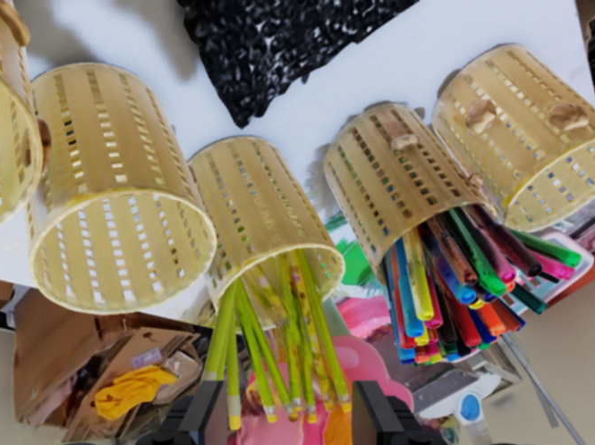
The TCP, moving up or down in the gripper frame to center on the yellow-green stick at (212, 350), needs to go 14 mm down.
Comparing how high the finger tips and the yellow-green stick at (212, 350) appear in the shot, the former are lower.
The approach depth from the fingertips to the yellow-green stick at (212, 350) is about 112 mm.
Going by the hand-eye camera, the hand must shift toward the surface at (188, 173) up.
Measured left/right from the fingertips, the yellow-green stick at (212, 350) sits 40 mm to the left.
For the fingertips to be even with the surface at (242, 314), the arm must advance 165 mm.
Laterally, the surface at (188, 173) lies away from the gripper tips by 48 mm to the left.
